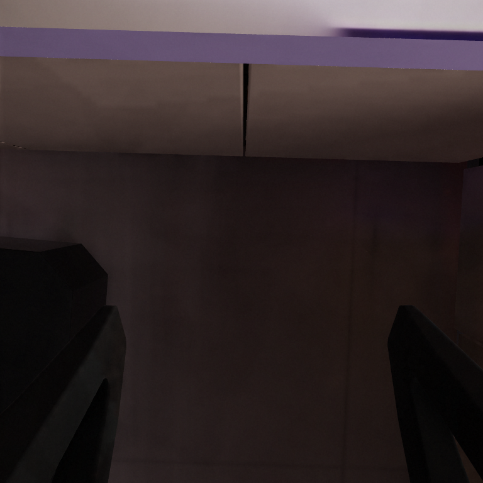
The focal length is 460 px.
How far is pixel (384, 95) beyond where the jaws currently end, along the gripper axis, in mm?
Approximately 332 mm.
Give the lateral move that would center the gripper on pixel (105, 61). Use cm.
10.5 cm to the left.
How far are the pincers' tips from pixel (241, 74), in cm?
Approximately 30.3 cm.
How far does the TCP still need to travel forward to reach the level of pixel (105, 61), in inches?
Approximately 11.1 in.
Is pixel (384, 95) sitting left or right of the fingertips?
Right.
